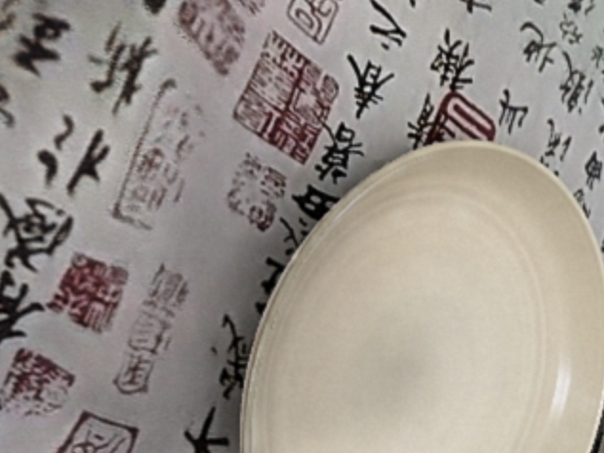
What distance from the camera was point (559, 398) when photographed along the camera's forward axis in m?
0.35

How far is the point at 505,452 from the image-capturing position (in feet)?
1.12

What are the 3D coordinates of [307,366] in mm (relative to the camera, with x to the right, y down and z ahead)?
(2, 52, 272)

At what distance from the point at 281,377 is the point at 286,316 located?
0.075 ft

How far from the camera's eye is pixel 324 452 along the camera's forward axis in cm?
28.0

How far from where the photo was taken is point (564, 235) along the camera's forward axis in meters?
0.33

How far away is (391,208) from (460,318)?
0.211ft

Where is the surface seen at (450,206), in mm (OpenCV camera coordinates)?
(60, -8, 305)

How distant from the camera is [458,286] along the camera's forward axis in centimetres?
31.4

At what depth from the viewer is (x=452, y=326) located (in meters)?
0.31

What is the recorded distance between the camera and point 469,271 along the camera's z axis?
317mm

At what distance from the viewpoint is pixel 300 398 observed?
0.27 meters

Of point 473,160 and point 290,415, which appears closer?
point 290,415

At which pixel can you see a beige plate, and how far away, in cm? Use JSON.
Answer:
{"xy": [435, 282], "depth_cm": 30.6}

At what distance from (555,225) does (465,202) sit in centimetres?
4.6

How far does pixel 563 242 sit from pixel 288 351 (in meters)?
0.14
